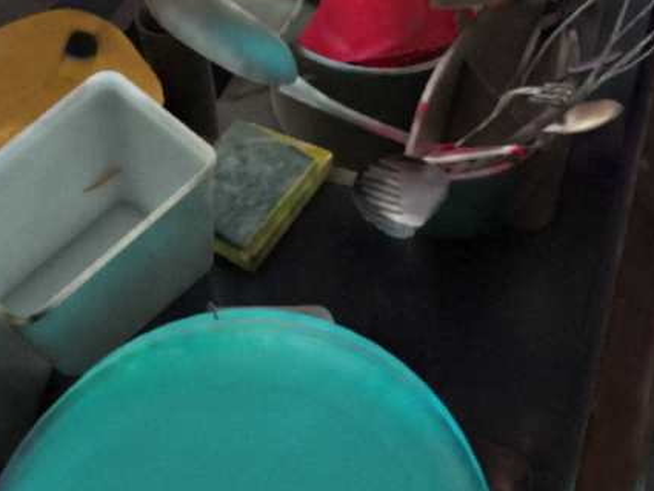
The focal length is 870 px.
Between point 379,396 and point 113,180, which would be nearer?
point 379,396

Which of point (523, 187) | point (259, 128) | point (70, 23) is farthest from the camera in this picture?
point (70, 23)

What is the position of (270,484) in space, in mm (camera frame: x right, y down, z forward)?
(-23, 96, 350)

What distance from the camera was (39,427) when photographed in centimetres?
36.8

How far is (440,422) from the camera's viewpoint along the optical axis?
37.8cm

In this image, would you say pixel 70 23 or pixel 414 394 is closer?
pixel 414 394

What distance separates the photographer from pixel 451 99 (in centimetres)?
68.5

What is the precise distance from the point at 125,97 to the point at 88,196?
0.291 ft

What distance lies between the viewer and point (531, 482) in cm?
53.0

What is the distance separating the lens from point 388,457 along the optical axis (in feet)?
1.17

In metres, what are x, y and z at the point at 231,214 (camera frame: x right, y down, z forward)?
(-0.070, -0.023, 0.643)

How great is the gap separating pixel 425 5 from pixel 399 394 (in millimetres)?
545

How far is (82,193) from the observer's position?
0.64 metres

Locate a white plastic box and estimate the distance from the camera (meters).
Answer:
(20, 242), 0.614 meters

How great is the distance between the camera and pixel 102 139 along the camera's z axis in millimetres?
630

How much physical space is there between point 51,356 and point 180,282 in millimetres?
104

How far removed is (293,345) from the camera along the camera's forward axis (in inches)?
14.82

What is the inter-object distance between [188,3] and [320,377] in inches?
8.79
